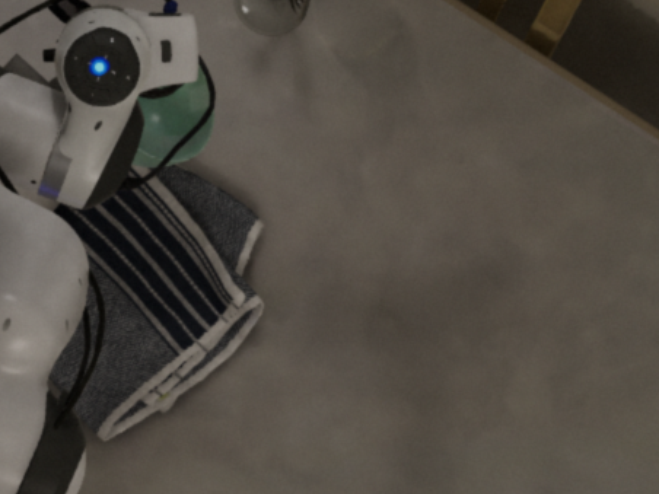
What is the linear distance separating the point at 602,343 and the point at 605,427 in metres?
0.089

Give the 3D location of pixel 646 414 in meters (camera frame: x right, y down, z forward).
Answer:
(0.324, 0.171, 4.549)

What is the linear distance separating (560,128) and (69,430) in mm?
1013

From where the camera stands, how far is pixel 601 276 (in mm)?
4584

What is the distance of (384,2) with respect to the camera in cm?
464.1

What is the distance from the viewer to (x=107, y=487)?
4471 mm

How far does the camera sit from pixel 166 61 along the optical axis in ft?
13.576

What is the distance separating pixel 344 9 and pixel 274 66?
9.7 centimetres

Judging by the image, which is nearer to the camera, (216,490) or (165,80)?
(165,80)

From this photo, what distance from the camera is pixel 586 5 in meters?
4.913

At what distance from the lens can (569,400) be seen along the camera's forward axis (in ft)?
14.910

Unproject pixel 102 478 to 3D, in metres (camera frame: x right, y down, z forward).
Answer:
(-0.228, 0.233, 4.473)

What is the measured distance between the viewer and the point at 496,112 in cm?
462.0

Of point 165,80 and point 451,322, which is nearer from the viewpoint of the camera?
point 165,80

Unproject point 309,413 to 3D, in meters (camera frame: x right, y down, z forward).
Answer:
(-0.020, 0.168, 4.513)

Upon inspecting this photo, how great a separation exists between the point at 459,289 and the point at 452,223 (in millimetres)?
70

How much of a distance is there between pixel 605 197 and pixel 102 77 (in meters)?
0.792

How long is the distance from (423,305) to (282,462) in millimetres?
222

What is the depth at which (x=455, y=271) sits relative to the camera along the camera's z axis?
4.569m

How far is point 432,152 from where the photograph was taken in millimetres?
4602
